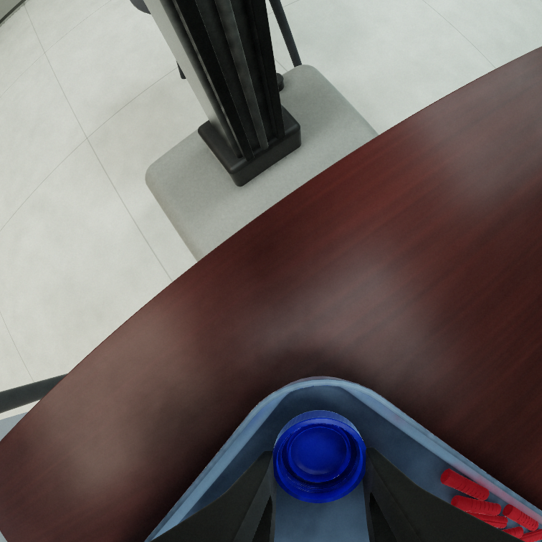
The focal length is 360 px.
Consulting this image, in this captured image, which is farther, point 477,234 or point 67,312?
point 67,312

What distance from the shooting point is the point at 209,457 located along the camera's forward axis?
129mm

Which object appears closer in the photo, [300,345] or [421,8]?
[300,345]

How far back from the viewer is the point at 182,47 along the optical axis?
1.049ft

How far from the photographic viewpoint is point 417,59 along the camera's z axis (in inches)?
35.36

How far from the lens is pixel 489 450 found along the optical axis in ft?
0.38

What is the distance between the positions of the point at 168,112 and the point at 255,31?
72.0 centimetres

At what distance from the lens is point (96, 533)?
5.15 inches

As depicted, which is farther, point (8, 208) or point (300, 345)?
point (8, 208)

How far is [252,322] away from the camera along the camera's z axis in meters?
0.13

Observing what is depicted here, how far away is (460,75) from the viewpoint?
0.88m

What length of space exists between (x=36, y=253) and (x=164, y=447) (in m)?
1.11

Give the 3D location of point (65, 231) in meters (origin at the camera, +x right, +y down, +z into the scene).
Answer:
(-0.629, -0.131, 0.964)

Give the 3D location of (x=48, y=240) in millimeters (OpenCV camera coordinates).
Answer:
(-700, -108, 970)

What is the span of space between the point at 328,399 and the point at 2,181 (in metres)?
1.41

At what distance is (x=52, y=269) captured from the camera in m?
0.96

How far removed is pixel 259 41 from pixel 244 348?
14.29 inches

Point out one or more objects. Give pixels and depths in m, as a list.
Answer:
- red wall anchor (449,475): 0.110 m
- blue bottle cap (307,468): 0.105 m
